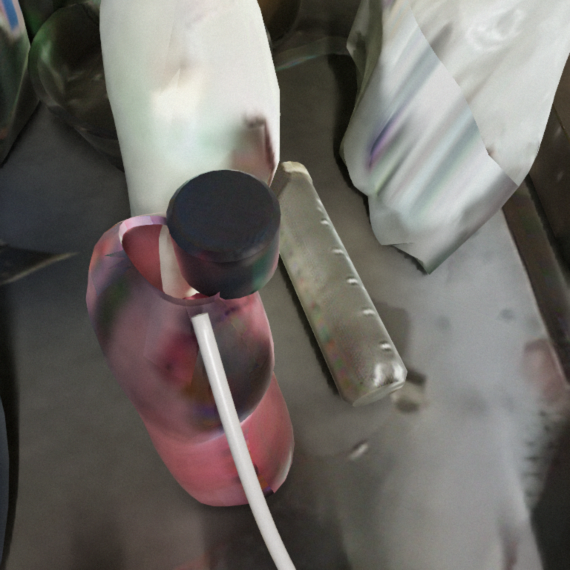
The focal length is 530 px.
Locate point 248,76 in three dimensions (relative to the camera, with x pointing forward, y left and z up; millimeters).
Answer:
(172, 12, 67)

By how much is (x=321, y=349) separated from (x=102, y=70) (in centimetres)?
25.2

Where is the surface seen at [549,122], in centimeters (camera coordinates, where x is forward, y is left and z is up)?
(37.1, -18.5, 11.3)

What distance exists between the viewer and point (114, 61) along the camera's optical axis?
18.3 centimetres

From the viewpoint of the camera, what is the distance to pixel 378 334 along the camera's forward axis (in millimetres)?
296

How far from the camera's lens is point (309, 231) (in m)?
0.324

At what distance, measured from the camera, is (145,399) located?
17.3 centimetres

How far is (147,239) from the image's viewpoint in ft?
0.696

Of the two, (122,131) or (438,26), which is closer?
(122,131)

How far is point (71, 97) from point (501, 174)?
28.8 cm

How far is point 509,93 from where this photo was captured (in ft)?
0.961

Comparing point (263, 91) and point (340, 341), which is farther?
point (340, 341)

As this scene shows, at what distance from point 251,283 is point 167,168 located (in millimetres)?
58

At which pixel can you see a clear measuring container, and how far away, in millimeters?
[348,307], 300 millimeters

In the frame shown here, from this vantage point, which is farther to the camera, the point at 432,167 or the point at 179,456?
the point at 432,167

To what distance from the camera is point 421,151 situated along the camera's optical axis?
1.088 feet

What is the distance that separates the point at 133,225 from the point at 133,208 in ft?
0.208

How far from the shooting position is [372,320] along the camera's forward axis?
300mm
